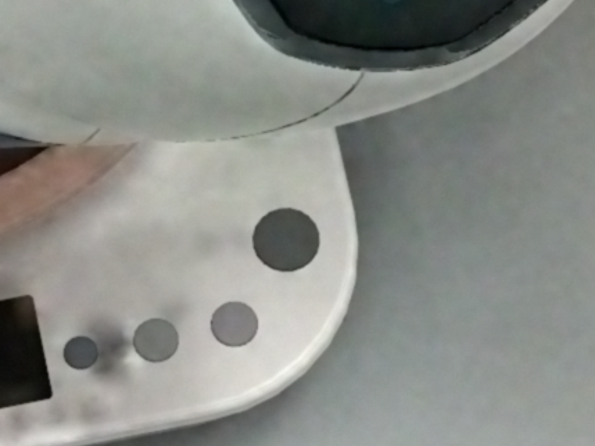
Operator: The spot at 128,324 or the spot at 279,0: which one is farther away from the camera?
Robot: the spot at 128,324
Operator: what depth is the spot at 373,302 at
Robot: 89.1cm
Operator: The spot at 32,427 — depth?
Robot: 84.7cm
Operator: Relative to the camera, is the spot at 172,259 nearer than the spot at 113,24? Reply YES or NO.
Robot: NO
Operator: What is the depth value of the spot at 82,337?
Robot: 85.2cm
